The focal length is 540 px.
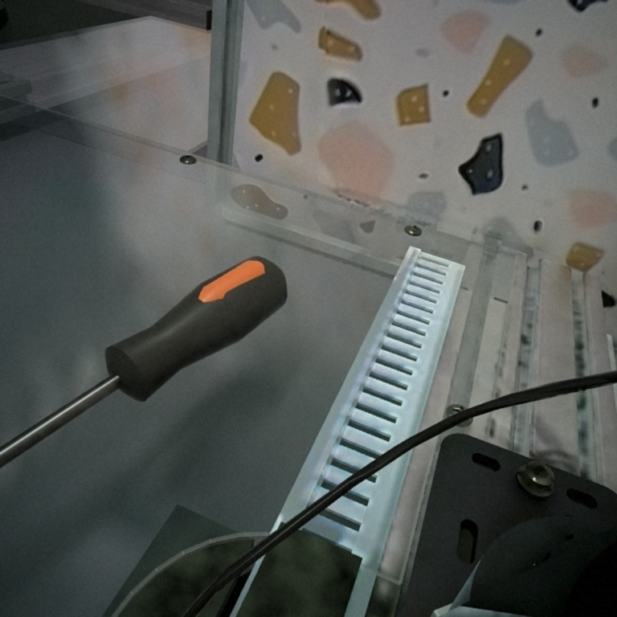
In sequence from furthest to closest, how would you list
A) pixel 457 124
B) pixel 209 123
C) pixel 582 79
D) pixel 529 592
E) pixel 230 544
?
pixel 209 123 → pixel 457 124 → pixel 582 79 → pixel 230 544 → pixel 529 592

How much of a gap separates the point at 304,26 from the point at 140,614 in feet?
1.129

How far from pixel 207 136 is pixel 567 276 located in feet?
0.961

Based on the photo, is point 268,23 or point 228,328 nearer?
point 228,328

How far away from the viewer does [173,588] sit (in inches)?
7.44

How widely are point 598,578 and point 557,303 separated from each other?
30.3 cm

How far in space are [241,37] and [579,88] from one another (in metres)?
0.228

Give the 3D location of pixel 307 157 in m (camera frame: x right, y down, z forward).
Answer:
(-0.001, -0.113, 0.405)

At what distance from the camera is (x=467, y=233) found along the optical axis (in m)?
0.391

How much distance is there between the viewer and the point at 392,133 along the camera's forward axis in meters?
0.374

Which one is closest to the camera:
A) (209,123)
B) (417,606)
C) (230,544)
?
(417,606)

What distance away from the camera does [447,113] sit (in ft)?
1.165

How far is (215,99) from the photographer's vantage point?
0.418 m

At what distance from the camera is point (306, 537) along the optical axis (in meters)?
0.183

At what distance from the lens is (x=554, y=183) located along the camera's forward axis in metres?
0.354

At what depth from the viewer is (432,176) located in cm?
37.9

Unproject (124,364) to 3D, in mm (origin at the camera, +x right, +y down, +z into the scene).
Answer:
(-70, 21, 204)

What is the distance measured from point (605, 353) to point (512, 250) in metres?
0.107

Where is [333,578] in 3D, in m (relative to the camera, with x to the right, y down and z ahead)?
(0.008, 0.087, 0.174)

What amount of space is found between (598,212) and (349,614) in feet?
0.992

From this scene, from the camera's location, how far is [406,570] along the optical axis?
184mm

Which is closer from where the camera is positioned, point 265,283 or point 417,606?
point 417,606

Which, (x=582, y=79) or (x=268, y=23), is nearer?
(x=582, y=79)
